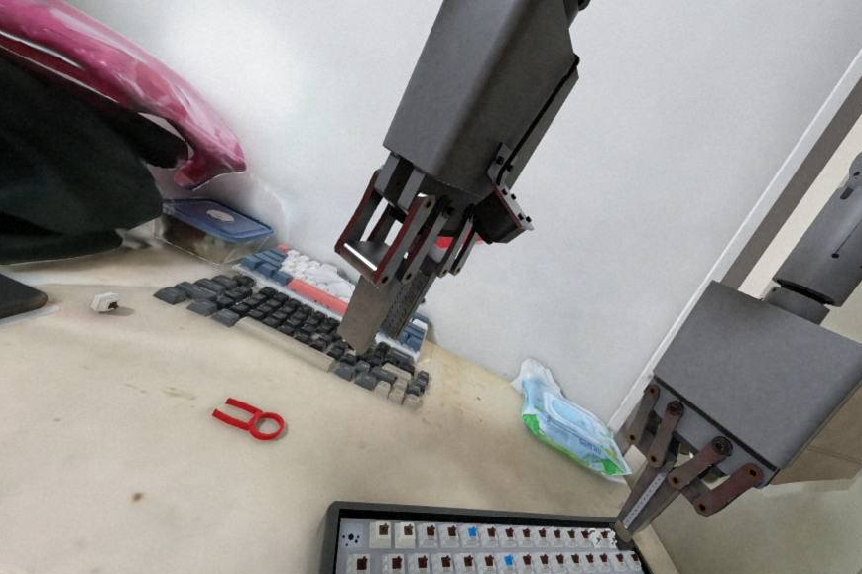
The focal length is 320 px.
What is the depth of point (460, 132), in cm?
13.9
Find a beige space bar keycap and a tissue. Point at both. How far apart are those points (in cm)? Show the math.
Beige space bar keycap: at (269, 332), depth ≈ 37.4 cm
Tissue: at (535, 372), depth ≈ 58.2 cm
Offset across the image ≈ 37.2 cm
Depth offset = 58.2 − 37.4 = 20.8 cm
Distance = √(offset across the image² + depth offset²) = √(37.2² + 20.8²) = 42.6 cm
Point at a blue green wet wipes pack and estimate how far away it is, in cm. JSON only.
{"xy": [546, 418], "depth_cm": 48.3}
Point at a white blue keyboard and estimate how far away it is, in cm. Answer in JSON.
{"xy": [268, 268], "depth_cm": 46.1}
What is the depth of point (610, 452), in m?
0.481
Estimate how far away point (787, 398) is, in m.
0.211
